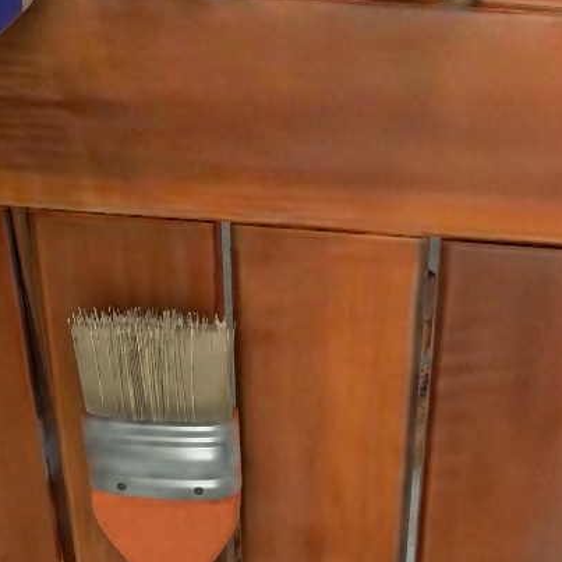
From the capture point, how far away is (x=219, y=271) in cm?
22.9

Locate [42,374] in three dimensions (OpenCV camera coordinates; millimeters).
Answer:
(-56, 22, 250)

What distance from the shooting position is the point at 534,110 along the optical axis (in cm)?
19.6

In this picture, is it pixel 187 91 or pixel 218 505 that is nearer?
pixel 187 91

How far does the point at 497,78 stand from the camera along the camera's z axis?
7.63 inches

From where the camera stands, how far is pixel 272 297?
0.742 feet

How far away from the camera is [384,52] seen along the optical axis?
194mm

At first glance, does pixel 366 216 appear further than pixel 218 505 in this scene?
No

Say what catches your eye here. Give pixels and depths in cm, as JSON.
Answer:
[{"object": "orange handled paint brush", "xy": [163, 398], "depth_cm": 23.0}]

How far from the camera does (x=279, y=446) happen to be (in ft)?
0.81

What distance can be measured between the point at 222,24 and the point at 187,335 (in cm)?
6.7

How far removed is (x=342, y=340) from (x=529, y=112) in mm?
66

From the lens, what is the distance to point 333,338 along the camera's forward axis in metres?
0.23

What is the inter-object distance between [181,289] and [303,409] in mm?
41

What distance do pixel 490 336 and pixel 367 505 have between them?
0.186 feet

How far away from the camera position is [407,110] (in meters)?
0.20

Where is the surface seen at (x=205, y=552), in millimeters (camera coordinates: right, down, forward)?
(-18, 65, 253)
